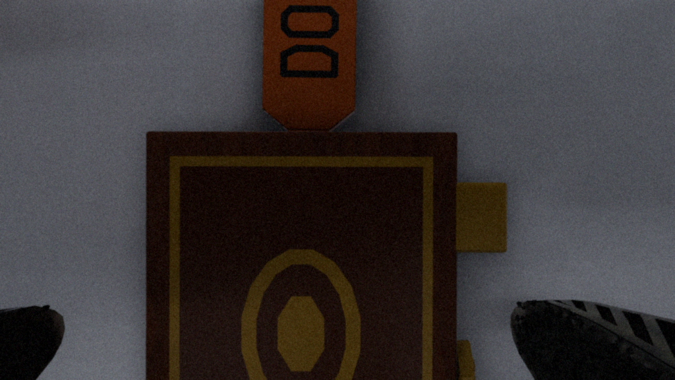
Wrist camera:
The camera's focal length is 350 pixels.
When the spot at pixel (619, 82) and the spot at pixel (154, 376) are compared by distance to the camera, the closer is the spot at pixel (154, 376).
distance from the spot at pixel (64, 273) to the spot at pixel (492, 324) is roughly 5 inches
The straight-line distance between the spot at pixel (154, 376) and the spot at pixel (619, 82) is 5 inches.
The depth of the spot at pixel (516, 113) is 4 inches.
